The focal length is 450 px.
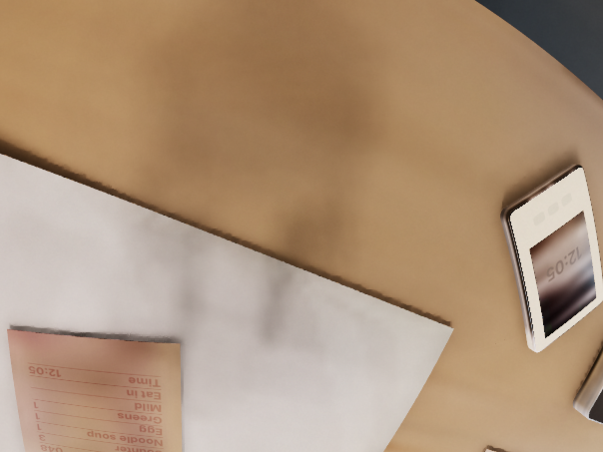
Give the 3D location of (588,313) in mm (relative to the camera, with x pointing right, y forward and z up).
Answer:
(178, 233, -50)

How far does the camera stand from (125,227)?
17.4 centimetres

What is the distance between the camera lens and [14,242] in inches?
6.42

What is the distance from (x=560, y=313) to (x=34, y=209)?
0.275 meters

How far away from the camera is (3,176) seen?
6.14 inches

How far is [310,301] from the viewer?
7.77 inches

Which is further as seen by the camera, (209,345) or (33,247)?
(209,345)

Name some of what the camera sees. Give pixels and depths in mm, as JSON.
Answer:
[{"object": "pink paper slip", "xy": [71, 424], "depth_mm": 180}, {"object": "small white digital clock", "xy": [561, 261], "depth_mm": 220}]

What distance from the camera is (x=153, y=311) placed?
183 mm

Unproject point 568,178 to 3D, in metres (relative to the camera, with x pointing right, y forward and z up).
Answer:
(0.146, 0.213, 0.025)

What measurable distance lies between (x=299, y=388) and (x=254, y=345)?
1.28 inches

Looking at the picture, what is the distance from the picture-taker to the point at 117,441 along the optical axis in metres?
0.187

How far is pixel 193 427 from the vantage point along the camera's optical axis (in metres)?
0.196

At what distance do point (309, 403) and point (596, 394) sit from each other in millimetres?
196

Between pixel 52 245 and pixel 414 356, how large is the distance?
0.587 ft

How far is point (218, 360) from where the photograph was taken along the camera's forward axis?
19.3 centimetres

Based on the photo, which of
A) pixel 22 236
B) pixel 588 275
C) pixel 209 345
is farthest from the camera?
pixel 588 275

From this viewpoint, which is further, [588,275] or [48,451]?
[588,275]
